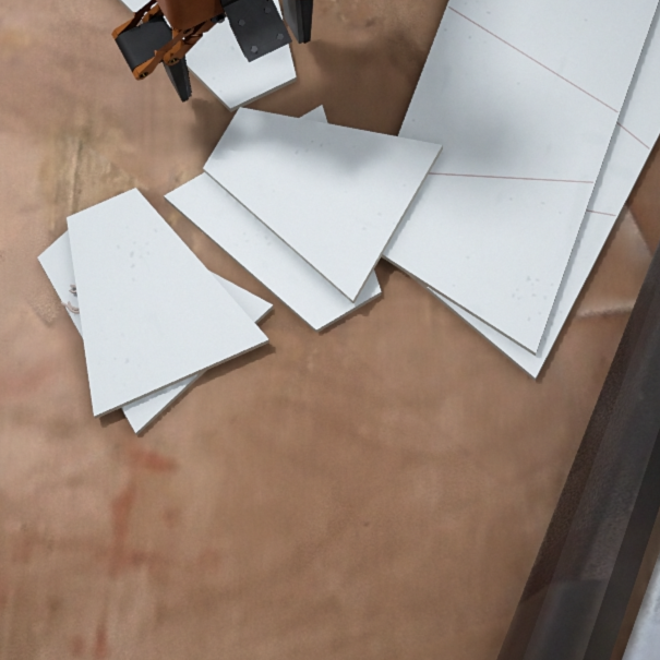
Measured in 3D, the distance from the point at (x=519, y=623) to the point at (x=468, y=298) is 0.6 feet.
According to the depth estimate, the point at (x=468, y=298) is 5.2 feet from the camera.
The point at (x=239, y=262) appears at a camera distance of 5.2 feet.
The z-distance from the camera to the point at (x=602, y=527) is 4.9 feet.
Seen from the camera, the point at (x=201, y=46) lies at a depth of 5.4 feet.
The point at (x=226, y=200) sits 5.3 feet from the camera.
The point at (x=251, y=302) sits 5.2 feet from the camera.
